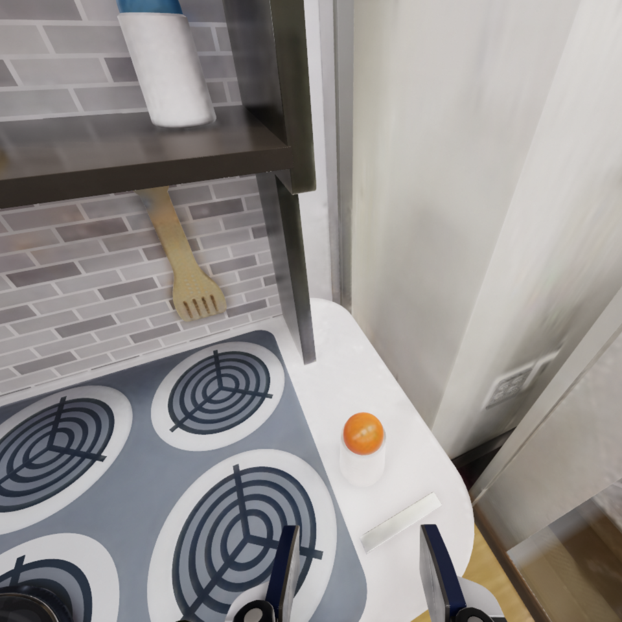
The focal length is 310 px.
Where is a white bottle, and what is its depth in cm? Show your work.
Position in the image: (172, 103)
Edge pixels: (135, 70), (196, 50)
Size in pixels = √((196 − 135)² + (70 − 50)²) = 64 px
Actual size ≈ 3.2 cm
Distance from the camera = focal length × actual size ÷ size in pixels = 310 × 3.2 ÷ 64 = 15.5 cm
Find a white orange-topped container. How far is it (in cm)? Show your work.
Position in the image: (365, 435)
Edge pixels: (340, 448), (385, 450)
Size in pixels = √((385 − 340)² + (450 − 448)²) = 45 px
Actual size ≈ 3.1 cm
Distance from the camera = focal length × actual size ÷ size in pixels = 310 × 3.1 ÷ 45 = 21.4 cm
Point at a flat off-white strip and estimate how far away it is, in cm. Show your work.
Position in the image: (417, 508)
Edge pixels: (362, 545), (438, 499)
Size in pixels = √((438 − 362)² + (545 − 499)²) = 89 px
Actual size ≈ 6.0 cm
Distance from the camera = focal length × actual size ÷ size in pixels = 310 × 6.0 ÷ 89 = 20.9 cm
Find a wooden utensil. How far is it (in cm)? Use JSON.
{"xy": [199, 303], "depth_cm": 30.4}
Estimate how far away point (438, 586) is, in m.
0.10
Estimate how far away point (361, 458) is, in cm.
19.9
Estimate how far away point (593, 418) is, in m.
0.45
